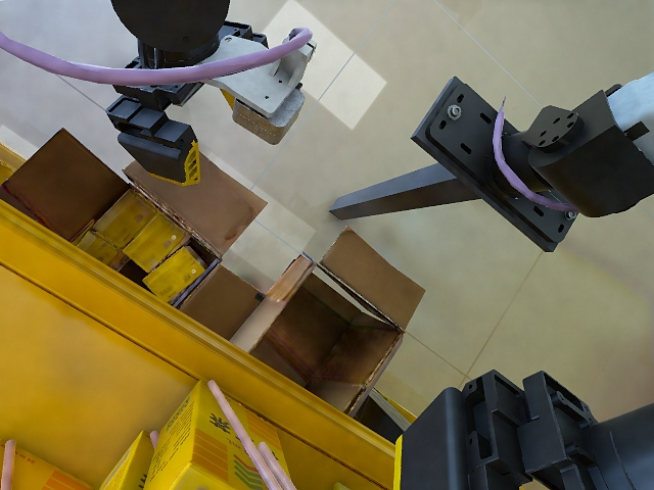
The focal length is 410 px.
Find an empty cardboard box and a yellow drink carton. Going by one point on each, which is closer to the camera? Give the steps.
Empty cardboard box: pixel (331, 337), depth ≈ 66.3 cm
Yellow drink carton: pixel (177, 284), depth ≈ 50.3 cm
Compare the depths: 50.3 < 66.3
Answer: yellow drink carton
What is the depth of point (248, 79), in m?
0.291
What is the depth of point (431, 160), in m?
1.137
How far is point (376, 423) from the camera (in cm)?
54.2
